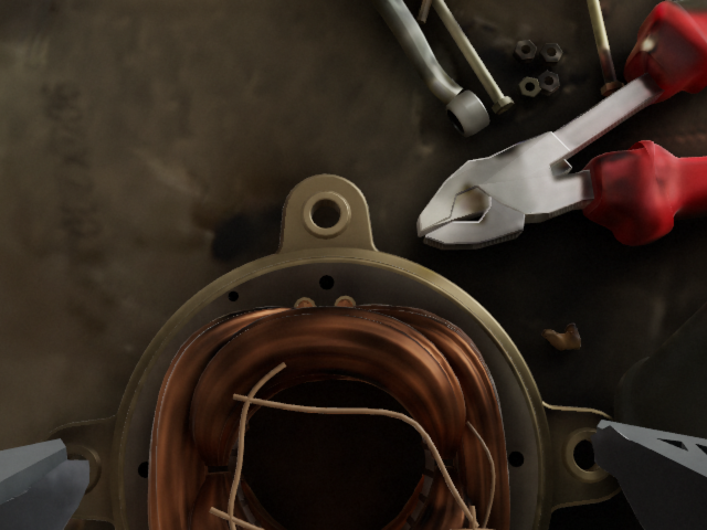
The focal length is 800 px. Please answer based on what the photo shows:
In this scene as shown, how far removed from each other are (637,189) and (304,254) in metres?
0.09

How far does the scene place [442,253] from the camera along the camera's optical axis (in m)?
0.23

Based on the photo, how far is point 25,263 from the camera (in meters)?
0.23

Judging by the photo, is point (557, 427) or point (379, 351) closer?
point (379, 351)

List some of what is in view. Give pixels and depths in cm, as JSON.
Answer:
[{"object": "red handled pliers", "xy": [664, 189], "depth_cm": 21.3}, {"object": "copper wound stator", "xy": [135, 472], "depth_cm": 17.3}, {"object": "small brown fragment", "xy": [565, 339], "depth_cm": 22.3}, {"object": "small silver spanner", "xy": [461, 114], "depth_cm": 22.7}, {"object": "long bolt", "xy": [455, 32], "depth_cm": 24.1}]

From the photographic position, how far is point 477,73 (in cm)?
23.9

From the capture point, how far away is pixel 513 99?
242 millimetres

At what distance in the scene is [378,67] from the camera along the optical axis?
243 mm

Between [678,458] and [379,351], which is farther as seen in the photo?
[379,351]

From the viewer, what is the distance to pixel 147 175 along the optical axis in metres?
0.23

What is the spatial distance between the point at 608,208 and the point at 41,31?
0.17m

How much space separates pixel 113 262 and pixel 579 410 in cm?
13.4

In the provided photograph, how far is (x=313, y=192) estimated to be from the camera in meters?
0.20

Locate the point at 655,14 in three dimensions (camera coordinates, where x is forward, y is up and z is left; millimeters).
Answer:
(227, 71, -85)

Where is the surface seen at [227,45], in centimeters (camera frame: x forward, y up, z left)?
(24.4, 6.7, 3.9)

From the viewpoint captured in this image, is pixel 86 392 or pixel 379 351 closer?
pixel 379 351

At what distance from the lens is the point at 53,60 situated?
0.24 m
